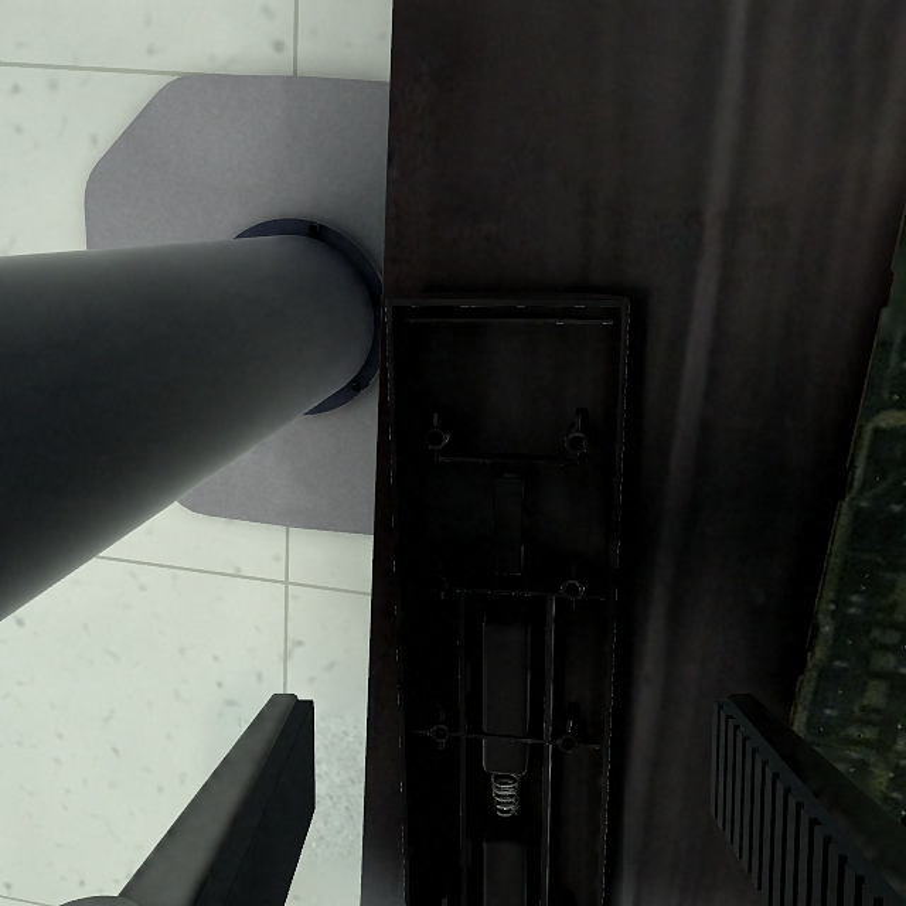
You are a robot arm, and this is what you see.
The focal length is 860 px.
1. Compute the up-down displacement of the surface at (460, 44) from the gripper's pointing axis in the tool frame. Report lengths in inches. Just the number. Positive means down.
-5.0
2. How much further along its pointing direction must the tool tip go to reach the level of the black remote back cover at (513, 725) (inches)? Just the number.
0.9
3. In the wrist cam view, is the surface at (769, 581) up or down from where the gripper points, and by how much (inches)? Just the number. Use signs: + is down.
-0.9
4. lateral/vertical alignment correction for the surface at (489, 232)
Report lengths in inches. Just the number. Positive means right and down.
(-0.1, -3.7)
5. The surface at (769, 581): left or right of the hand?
right
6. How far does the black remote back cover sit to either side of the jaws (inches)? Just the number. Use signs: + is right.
0.1
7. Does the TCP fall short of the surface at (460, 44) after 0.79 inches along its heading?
no
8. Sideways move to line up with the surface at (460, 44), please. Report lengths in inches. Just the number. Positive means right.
-0.4
